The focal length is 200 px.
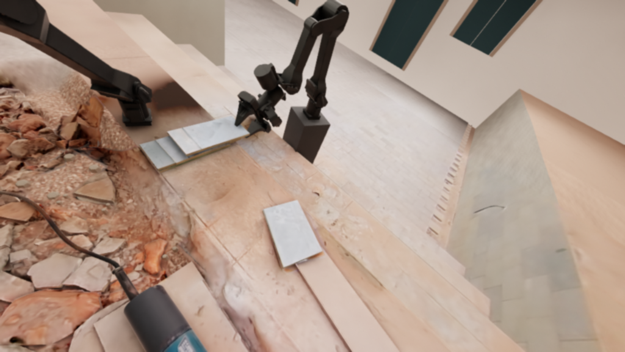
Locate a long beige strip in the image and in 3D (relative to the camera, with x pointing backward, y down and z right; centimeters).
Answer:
(357,327), at (-41.3, 31.0, 9.3)

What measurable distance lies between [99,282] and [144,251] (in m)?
0.079

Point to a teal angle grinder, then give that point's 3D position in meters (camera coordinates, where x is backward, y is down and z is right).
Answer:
(146, 316), at (-0.321, 0.225, -0.265)

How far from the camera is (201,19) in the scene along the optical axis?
1625mm

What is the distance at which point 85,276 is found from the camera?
38.4cm

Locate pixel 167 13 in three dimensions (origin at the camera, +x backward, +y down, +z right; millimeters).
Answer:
(-1451, -1174, -1046)

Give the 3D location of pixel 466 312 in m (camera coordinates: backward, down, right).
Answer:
(-0.697, 0.473, 0.532)

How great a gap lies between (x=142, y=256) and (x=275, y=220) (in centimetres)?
29.3

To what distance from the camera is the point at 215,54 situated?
1890 millimetres

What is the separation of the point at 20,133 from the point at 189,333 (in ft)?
2.200

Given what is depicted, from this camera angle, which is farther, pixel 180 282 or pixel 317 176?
pixel 317 176

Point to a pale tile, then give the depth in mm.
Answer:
[211, 130], 609 mm

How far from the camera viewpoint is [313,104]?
0.848 metres

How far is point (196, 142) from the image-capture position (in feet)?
1.841

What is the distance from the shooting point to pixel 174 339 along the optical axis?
0.314 meters

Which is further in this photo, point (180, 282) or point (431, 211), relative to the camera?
point (431, 211)

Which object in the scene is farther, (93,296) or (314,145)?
(314,145)

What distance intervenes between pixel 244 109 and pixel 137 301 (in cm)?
54.0

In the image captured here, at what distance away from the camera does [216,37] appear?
180.3 cm

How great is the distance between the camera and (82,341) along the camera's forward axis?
0.322 meters
